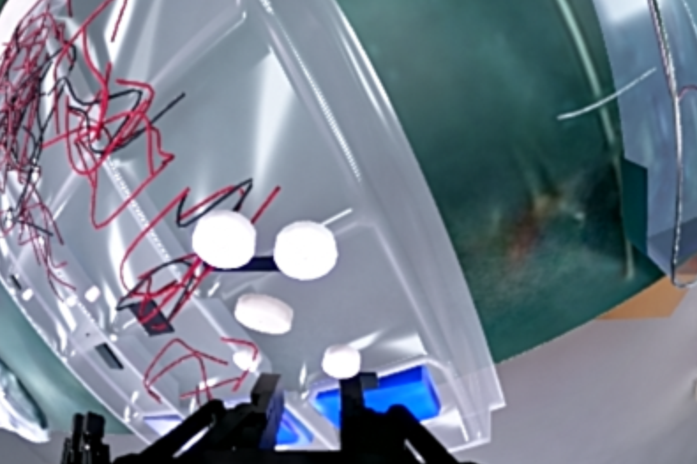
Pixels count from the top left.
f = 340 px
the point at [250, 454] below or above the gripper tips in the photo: below
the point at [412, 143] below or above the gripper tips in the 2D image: above
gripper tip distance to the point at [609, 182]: 17.4 centimeters
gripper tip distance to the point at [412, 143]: 11.1 centimeters
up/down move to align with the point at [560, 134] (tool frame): 10.7 centimeters up
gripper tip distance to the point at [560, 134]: 15.7 centimeters
